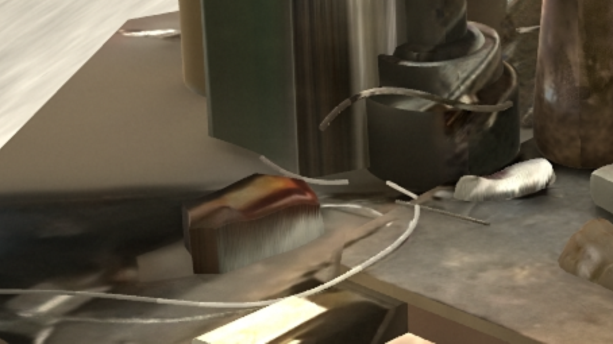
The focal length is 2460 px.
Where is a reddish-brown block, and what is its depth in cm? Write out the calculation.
Position in the image: (254, 211)
Endpoints: (183, 243), (317, 195)
Apparent size = sqrt((317 - 183)**2 + (243 - 195)**2) = 142 px
Real size ~ 12.7 cm
Depth = focal length * real size / apparent size = 2460 * 12.7 / 142 = 220.0 cm
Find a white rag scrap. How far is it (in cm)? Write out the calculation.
Position in the image: (492, 188)
Endpoints: (453, 195), (553, 171)
Apparent size = sqrt((553 - 453)**2 + (195 - 171)**2) = 103 px
Real size ~ 9.6 cm
Depth = focal length * real size / apparent size = 2460 * 9.6 / 103 = 229.3 cm
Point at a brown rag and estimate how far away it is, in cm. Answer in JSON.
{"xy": [602, 261], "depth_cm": 207.2}
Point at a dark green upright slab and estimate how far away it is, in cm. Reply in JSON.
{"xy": [281, 57], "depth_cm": 227.1}
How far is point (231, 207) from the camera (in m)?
2.16
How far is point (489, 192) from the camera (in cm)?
221.3
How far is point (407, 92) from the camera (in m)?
2.23
